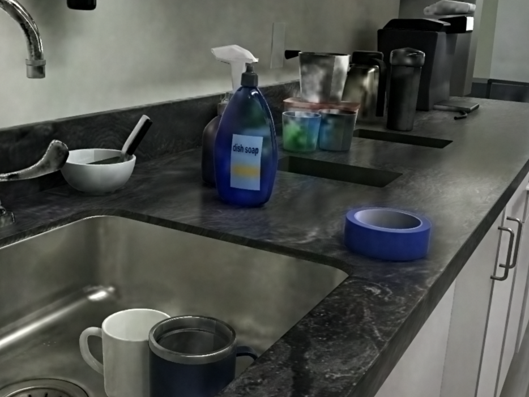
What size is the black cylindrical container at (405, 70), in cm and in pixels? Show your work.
Physical span ~ 21.0 cm
Opposite edges: (403, 131), (407, 47)
Span in pixels = sqrt((407 - 403)**2 + (131 - 47)**2) = 84 px
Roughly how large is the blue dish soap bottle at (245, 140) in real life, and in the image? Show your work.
Physical span ~ 19.8 cm
Opposite edges: (245, 71), (245, 206)
Span in pixels = 206 - 71 = 135 px
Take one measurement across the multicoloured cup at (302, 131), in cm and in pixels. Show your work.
Physical span ~ 7.5 cm
Opposite edges: (282, 131), (318, 131)
Span in pixels = 318 - 282 = 36 px
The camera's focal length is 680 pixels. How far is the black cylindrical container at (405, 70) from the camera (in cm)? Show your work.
Depth = focal length * physical span / span in pixels = 680 * 21.0 / 84 = 170.0 cm
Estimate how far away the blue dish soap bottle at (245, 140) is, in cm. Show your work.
Depth = focal length * physical span / span in pixels = 680 * 19.8 / 135 = 99.7 cm
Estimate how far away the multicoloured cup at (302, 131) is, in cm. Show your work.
Depth = focal length * physical span / span in pixels = 680 * 7.5 / 36 = 141.7 cm
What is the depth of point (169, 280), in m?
0.956
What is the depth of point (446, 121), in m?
1.943
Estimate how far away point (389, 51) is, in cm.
213.8
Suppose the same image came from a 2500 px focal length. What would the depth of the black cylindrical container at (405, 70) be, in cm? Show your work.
Depth = focal length * physical span / span in pixels = 2500 * 21.0 / 84 = 625.0 cm
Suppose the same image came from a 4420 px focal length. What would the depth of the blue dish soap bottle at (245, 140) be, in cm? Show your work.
Depth = focal length * physical span / span in pixels = 4420 * 19.8 / 135 = 648.3 cm
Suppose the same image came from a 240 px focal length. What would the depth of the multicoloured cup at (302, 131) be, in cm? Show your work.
Depth = focal length * physical span / span in pixels = 240 * 7.5 / 36 = 50.0 cm
